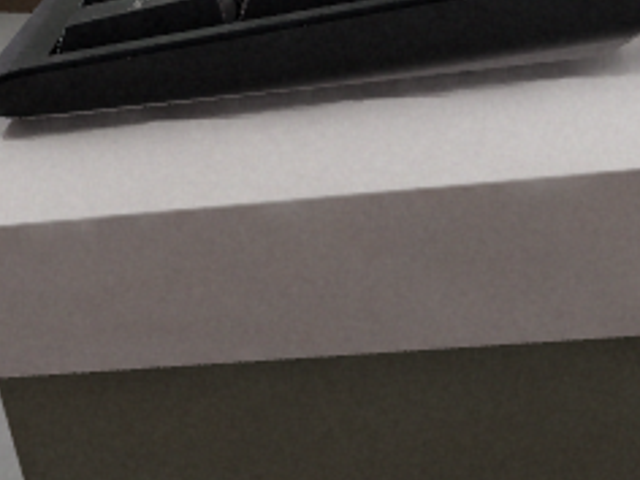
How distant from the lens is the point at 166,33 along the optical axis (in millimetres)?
245

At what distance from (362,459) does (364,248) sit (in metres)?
0.046

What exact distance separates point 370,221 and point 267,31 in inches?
2.00

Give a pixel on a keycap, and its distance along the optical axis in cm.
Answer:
[134, 17], 24.5 cm

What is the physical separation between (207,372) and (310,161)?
4.3 centimetres

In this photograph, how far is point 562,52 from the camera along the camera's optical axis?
0.802 feet

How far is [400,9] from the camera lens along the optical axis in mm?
234

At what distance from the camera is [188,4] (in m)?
0.244

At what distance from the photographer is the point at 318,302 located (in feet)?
0.705

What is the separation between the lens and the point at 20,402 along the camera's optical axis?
0.230m

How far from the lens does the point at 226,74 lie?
24.1cm

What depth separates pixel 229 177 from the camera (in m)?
0.216

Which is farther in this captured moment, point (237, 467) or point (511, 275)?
point (237, 467)

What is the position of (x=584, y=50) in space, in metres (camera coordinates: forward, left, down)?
(0.244, -0.051, -0.037)

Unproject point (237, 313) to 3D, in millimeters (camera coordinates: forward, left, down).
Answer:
(216, 15, 13)

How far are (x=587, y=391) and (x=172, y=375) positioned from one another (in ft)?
0.245
